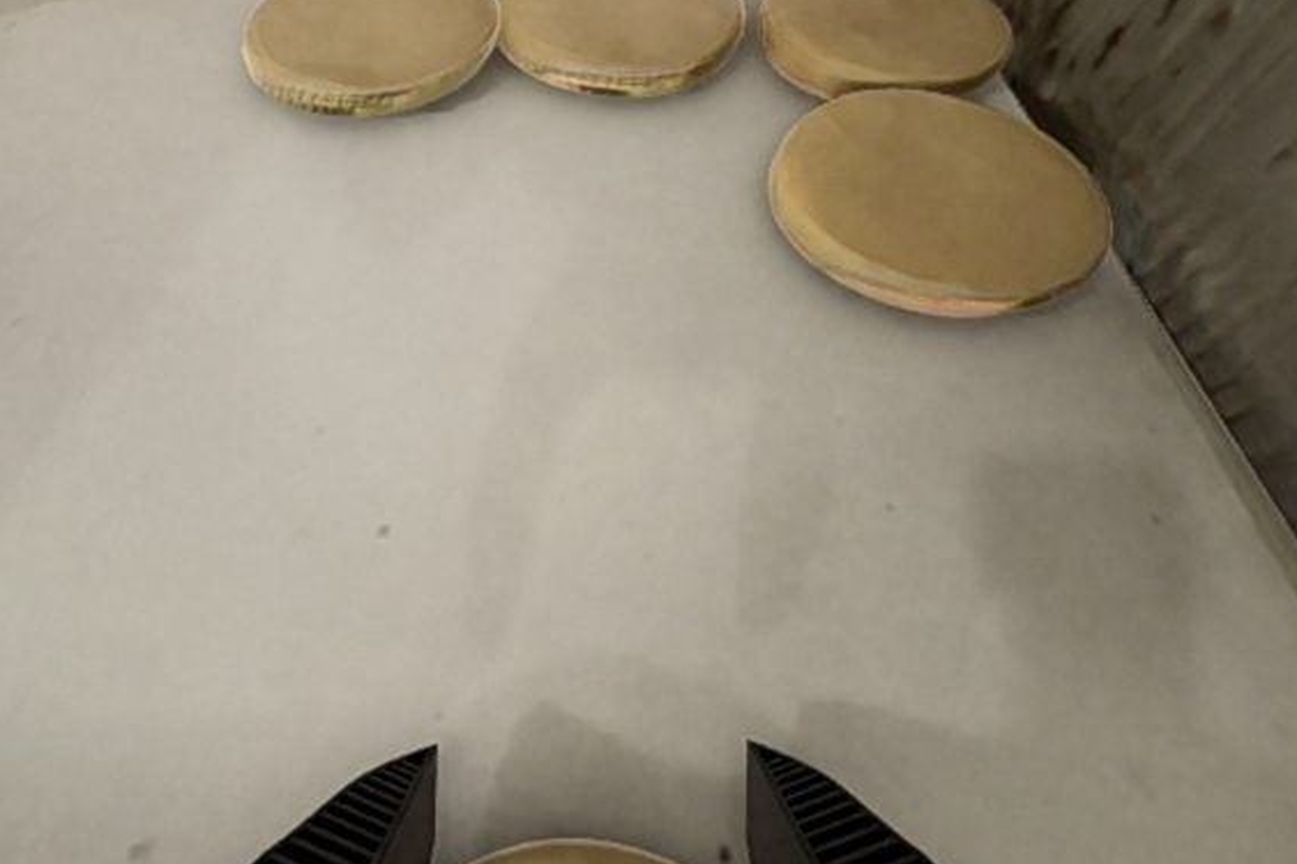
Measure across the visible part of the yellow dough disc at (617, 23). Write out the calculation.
Physical size ≈ 14.4 cm
Edges: (499, 23), (743, 23)
Size in the image = 743 - 499 = 244 px
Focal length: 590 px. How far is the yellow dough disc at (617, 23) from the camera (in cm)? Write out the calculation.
Depth = focal length * physical size / size in the image = 590 * 14.4 / 244 = 34.8 cm
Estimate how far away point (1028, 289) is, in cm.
23.9
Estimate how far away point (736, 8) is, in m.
0.358
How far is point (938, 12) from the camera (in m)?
0.355
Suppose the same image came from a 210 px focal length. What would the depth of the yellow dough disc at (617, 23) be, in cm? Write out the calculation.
Depth = focal length * physical size / size in the image = 210 * 14.4 / 244 = 12.4 cm
